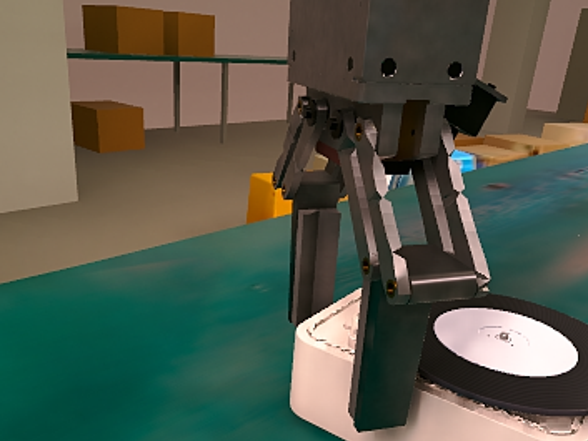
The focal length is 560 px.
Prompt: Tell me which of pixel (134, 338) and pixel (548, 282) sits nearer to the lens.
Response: Pixel (134, 338)

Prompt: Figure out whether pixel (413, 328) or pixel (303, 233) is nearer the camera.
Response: Pixel (413, 328)

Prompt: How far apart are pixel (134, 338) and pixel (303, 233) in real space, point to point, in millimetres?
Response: ~126 millimeters

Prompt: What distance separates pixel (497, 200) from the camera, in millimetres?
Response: ~707 millimeters

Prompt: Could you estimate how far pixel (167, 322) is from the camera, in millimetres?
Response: ~343 millimeters

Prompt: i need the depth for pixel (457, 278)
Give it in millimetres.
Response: ~171 millimeters

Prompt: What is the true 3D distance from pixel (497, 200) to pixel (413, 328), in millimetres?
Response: ~553 millimeters

